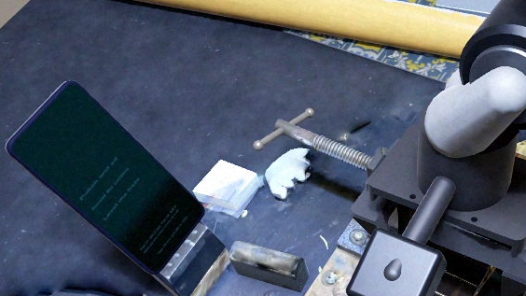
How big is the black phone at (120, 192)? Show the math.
Physical size ≈ 15.0 cm
Endpoints: (35, 111), (178, 248)
Size in the image = √((178 − 35)² + (248 − 111)²) = 198 px
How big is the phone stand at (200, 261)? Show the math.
Physical size ≈ 6.1 cm
Endpoints: (172, 293), (220, 240)
Size in the image = √((220 − 172)² + (293 − 240)²) = 72 px
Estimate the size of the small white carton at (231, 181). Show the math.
Physical size ≈ 4.6 cm
Endpoints: (211, 204), (243, 168)
Size in the image = √((243 − 211)² + (204 − 168)²) = 48 px
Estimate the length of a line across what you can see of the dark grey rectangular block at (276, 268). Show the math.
Physical size ≈ 7.2 cm
Endpoints: (228, 254), (308, 277)
Size in the image = √((308 − 228)² + (277 − 254)²) = 83 px
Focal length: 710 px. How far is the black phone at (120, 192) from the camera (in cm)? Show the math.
Depth = focal length × physical size / size in the image = 710 × 15.0 / 198 = 53.8 cm
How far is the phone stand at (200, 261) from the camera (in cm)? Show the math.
Depth = focal length × physical size / size in the image = 710 × 6.1 / 72 = 60.2 cm
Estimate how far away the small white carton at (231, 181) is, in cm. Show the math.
Depth = focal length × physical size / size in the image = 710 × 4.6 / 48 = 68.0 cm
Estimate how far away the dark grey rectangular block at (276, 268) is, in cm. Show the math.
Depth = focal length × physical size / size in the image = 710 × 7.2 / 83 = 61.6 cm
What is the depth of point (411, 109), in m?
0.712
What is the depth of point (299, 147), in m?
0.706
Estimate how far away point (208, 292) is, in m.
0.634
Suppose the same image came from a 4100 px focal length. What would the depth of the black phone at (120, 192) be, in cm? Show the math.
Depth = focal length × physical size / size in the image = 4100 × 15.0 / 198 = 310.6 cm
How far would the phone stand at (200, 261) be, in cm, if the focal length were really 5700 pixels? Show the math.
Depth = focal length × physical size / size in the image = 5700 × 6.1 / 72 = 482.9 cm
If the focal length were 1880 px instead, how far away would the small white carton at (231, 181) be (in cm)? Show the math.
Depth = focal length × physical size / size in the image = 1880 × 4.6 / 48 = 180.2 cm
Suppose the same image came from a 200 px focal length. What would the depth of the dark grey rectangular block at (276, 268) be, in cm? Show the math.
Depth = focal length × physical size / size in the image = 200 × 7.2 / 83 = 17.3 cm
